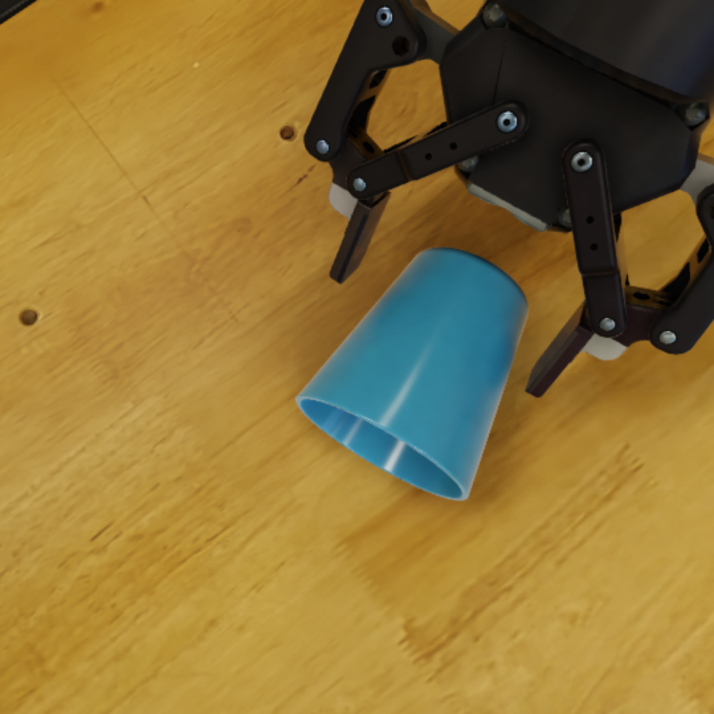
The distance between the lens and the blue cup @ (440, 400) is 21.6 centimeters.
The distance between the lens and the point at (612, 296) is 20.4 centimeters.
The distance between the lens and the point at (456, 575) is 27.2 centimeters.
